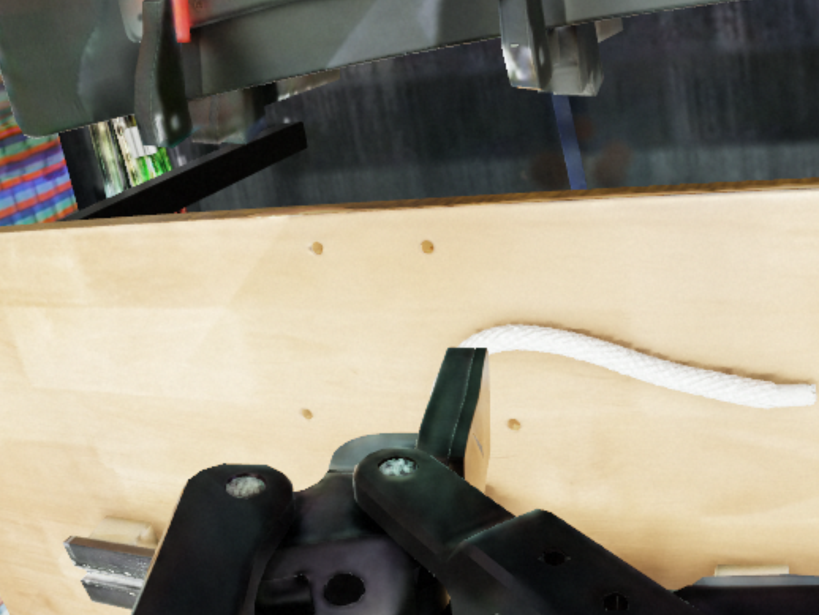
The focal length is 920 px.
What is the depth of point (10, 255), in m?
0.693
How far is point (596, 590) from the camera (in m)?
0.082
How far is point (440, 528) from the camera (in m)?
0.098
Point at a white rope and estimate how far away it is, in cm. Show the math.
Location: (626, 358)
Opposite edges: (479, 332), (815, 400)
Apparent size = sqrt((815 - 479)^2 + (400 - 332)^2) = 343 px
Actual size: about 20.9 cm
Distance from the camera = focal length * actual size / apparent size = 920 * 20.9 / 343 = 56.1 cm
